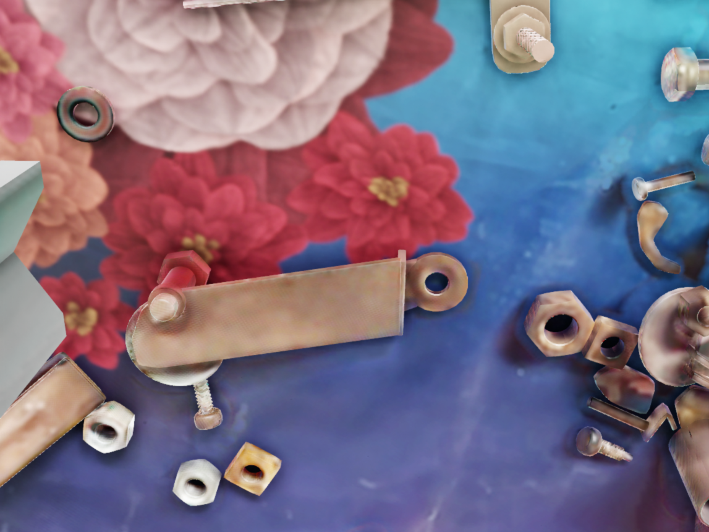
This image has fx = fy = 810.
### Before the grasp: does the square metal fastener at (x=233, y=473) fit within a 3 cm grip aperture? (Y/N)
Y

